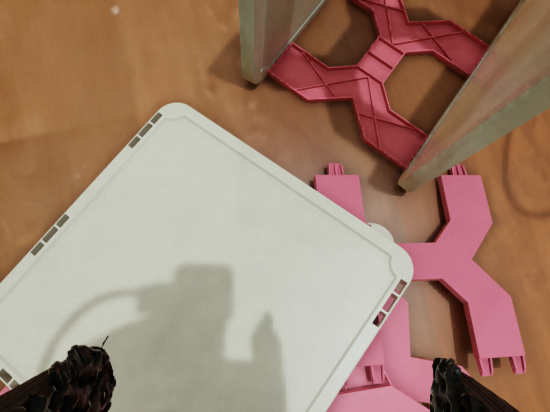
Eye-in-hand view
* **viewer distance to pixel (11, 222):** 374 mm
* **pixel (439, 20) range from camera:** 438 mm
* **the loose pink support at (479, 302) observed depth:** 353 mm
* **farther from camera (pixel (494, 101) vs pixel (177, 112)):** pixel (177, 112)
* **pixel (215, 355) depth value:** 317 mm
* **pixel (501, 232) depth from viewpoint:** 396 mm
